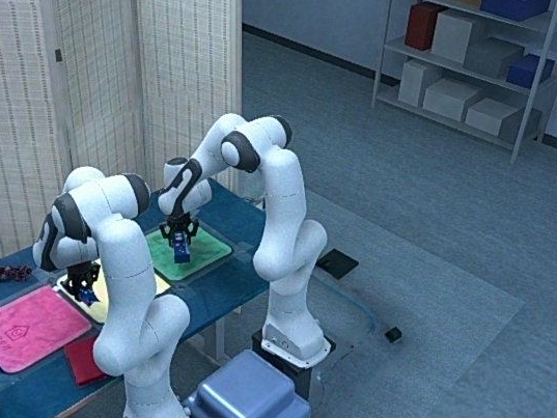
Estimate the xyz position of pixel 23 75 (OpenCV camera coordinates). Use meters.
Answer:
(-0.879, -0.461, 2.250)

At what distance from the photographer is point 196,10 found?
244.0 centimetres

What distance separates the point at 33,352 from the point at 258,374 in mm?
674

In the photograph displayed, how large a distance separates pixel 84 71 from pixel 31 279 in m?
0.784

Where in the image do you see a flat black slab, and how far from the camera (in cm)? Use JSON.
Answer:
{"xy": [344, 263], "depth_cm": 351.8}

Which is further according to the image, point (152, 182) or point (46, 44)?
point (152, 182)

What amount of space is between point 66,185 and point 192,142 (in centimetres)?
130.1

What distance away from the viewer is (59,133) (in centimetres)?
237.4

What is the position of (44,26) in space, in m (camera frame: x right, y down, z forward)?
(-0.775, -0.604, 2.158)

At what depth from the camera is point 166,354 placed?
1584 mm

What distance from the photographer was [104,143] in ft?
8.780

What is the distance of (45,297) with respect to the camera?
84.26 inches

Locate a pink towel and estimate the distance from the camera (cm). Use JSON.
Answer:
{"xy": [16, 318], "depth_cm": 205.2}

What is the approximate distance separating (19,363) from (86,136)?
958mm

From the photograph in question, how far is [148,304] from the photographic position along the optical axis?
1.477m

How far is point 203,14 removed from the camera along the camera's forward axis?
7.972ft

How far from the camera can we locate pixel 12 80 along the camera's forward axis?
2260mm

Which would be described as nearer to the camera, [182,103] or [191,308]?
[191,308]

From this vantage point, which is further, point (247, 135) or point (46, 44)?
point (46, 44)
